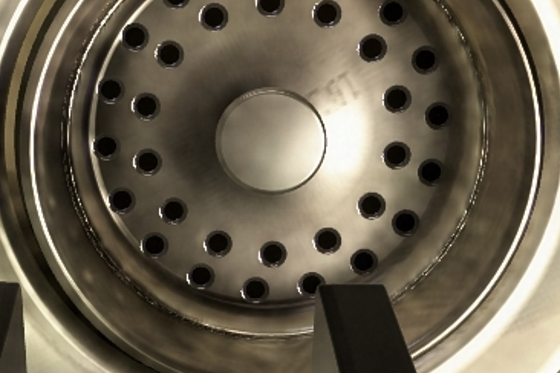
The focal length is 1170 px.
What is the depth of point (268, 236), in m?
0.207
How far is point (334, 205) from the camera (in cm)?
20.6
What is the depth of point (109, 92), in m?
0.203
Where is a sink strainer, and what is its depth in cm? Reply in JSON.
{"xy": [158, 104], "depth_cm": 20.3}
